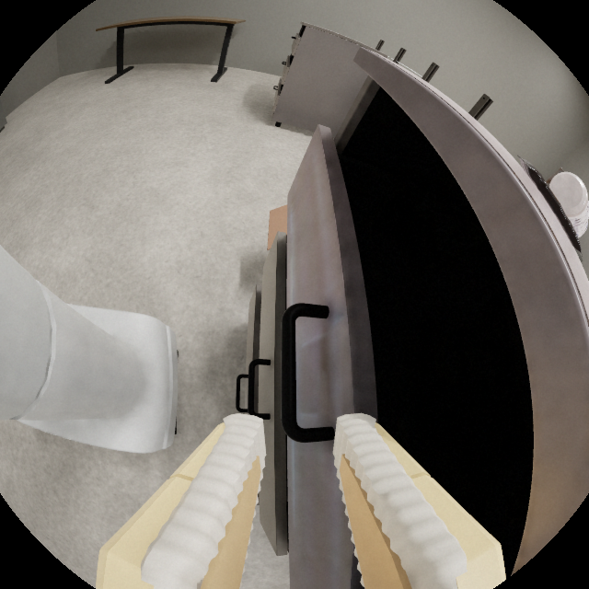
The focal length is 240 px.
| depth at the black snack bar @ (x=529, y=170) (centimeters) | 14.4 |
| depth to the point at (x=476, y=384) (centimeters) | 32.0 |
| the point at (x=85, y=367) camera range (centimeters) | 19.9 |
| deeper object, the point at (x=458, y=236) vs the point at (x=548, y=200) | point at (x=458, y=236) |
